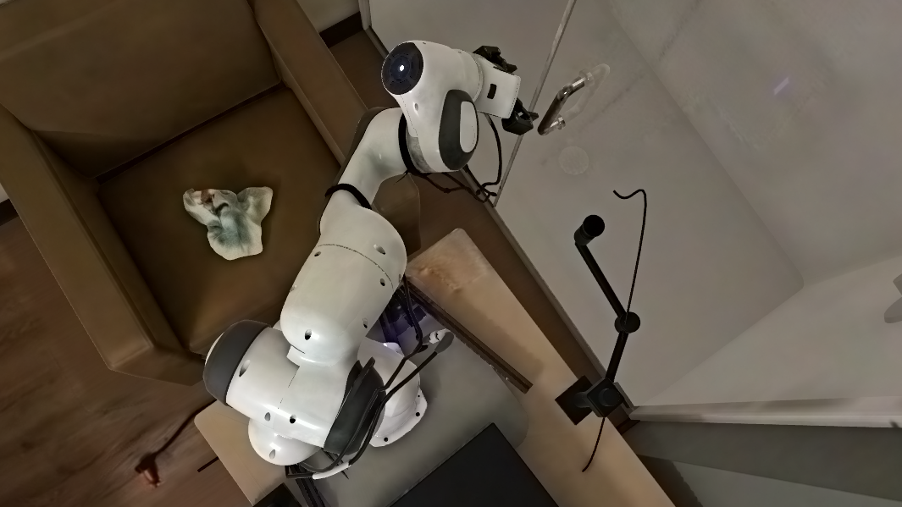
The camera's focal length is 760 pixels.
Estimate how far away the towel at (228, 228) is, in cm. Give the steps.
Actual span ≈ 17.3 cm
Edges: (227, 190), (230, 259)
Span in pixels = √((230 − 227)² + (259 − 190)²) = 69 px
Distance = focal length × actual span / span in pixels = 760 × 17.3 / 69 = 190.6 cm
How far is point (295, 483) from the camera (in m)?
1.546
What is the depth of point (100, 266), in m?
1.633
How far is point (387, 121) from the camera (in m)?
1.065
